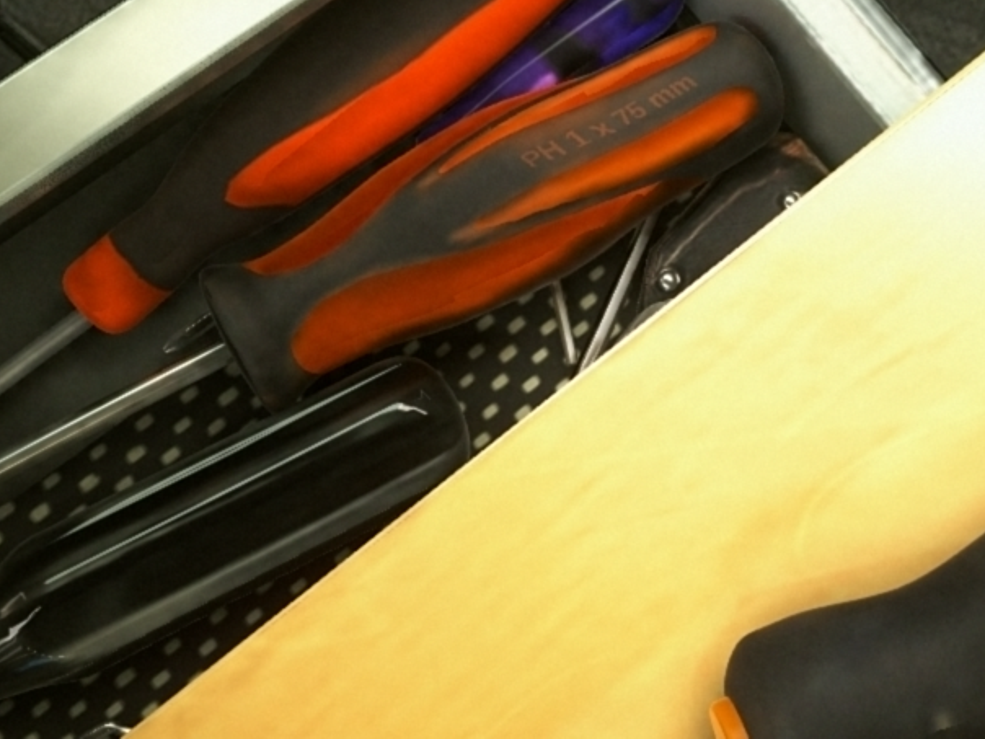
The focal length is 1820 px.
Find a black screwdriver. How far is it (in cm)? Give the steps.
Location: (242, 508)
Endpoints: (133, 484), (202, 616)
Span in the image = √((202 − 133)² + (616 − 484)²) = 149 px
True span ≈ 2.6 cm
Depth = focal length × true span ÷ span in the image = 1820 × 2.6 ÷ 149 = 31.8 cm
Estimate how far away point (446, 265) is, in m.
0.32
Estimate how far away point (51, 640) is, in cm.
29.8
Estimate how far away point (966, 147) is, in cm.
24.3
